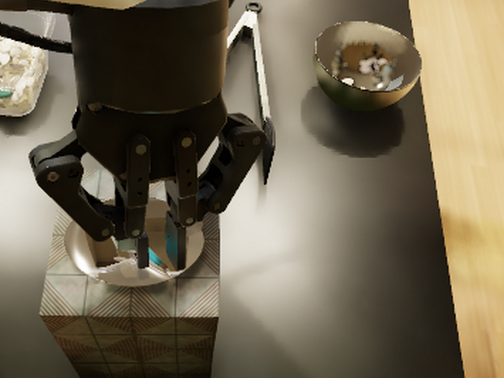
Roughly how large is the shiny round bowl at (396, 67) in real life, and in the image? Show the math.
Actual size: about 12.6 cm
Edge pixels: (313, 66), (421, 66)
Apparent size = 421 - 313 = 108 px
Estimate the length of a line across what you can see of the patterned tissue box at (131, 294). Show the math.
Actual size: about 10.9 cm
Edge pixels: (42, 291), (219, 298)
Apparent size = sqrt((219 - 42)^2 + (298 - 291)^2) = 177 px
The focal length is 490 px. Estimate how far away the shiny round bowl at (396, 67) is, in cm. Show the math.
Distance from the camera = focal length * actual size / apparent size = 490 * 12.6 / 108 = 57.2 cm
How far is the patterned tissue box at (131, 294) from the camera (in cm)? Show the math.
Distance from the camera = focal length * actual size / apparent size = 490 * 10.9 / 177 = 30.2 cm
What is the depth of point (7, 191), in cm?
49.5
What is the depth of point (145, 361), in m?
0.36
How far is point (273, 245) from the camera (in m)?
0.48
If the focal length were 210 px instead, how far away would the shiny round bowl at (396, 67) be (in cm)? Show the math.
Distance from the camera = focal length * actual size / apparent size = 210 * 12.6 / 108 = 24.5 cm
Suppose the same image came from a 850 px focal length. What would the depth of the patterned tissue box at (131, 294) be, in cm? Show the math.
Distance from the camera = focal length * actual size / apparent size = 850 * 10.9 / 177 = 52.3 cm
